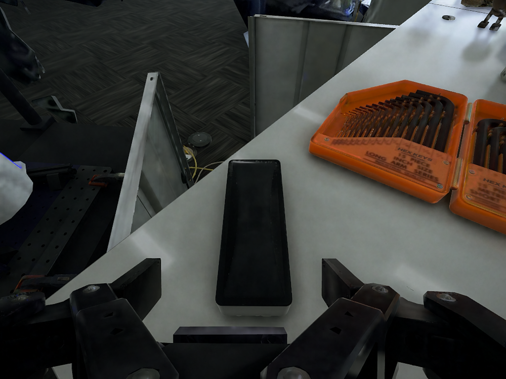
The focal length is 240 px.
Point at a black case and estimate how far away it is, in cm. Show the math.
Location: (250, 197)
Opposite edges: (253, 159), (253, 315)
Apparent size = 315 - 159 = 156 px
Actual size: about 12.3 cm
Depth = focal length * actual size / apparent size = 240 * 12.3 / 156 = 18.9 cm
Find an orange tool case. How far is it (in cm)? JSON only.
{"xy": [408, 139], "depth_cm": 25.7}
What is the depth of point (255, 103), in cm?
92.0
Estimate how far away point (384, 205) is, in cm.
22.3
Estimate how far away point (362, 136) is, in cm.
26.0
